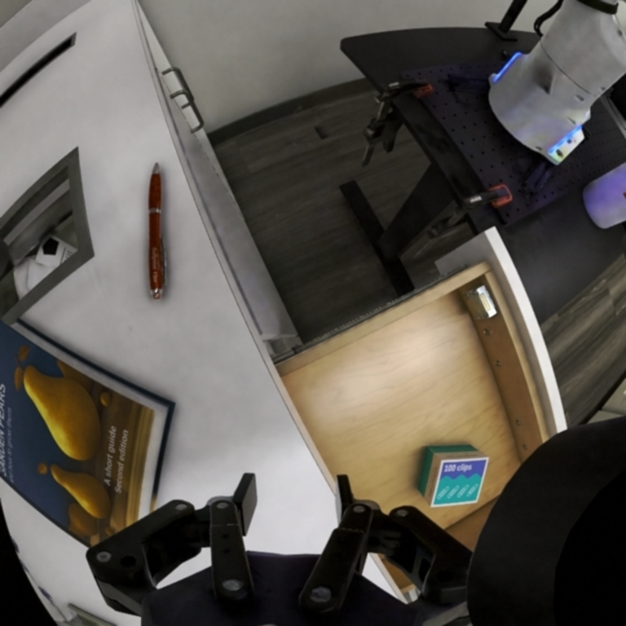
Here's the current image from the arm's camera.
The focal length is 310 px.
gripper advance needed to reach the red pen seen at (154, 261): 2.4 in.
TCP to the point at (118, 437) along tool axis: 1.3 in.
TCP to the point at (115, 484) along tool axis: 1.3 in.
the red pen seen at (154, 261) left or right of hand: Left.
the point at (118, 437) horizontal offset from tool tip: 5.6 in left.
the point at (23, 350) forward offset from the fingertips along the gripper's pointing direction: 1.2 in.
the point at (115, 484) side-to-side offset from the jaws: 6.1 in left.
